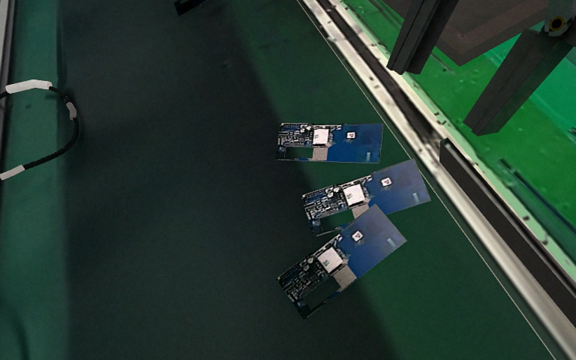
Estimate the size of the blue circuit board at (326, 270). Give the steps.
Real span ≈ 9.8 cm
Edges: (289, 299), (390, 222)
Span in the image = √((390 - 289)² + (299 - 222)²) = 127 px
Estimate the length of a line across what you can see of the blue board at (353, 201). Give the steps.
Real span ≈ 9.8 cm
Edges: (307, 217), (422, 179)
Span in the image = √((422 - 307)² + (217 - 179)²) = 121 px
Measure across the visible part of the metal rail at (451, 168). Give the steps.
Real span ≈ 4.0 cm
Edges: (429, 185), (469, 156)
Span in the image = √((469 - 429)² + (185 - 156)²) = 49 px
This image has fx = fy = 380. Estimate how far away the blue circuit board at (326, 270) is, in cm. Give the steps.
Distance = focal length × real span / span in the image = 380 × 9.8 / 127 = 29.3 cm
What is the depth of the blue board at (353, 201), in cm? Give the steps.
Distance = focal length × real span / span in the image = 380 × 9.8 / 121 = 30.8 cm
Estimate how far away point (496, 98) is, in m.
0.20
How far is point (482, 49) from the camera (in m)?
0.35
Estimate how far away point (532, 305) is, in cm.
24.6
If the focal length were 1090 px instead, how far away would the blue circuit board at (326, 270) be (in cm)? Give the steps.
Distance = focal length × real span / span in the image = 1090 × 9.8 / 127 = 84.1 cm
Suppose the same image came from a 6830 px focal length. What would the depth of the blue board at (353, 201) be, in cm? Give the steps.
Distance = focal length × real span / span in the image = 6830 × 9.8 / 121 = 553.2 cm
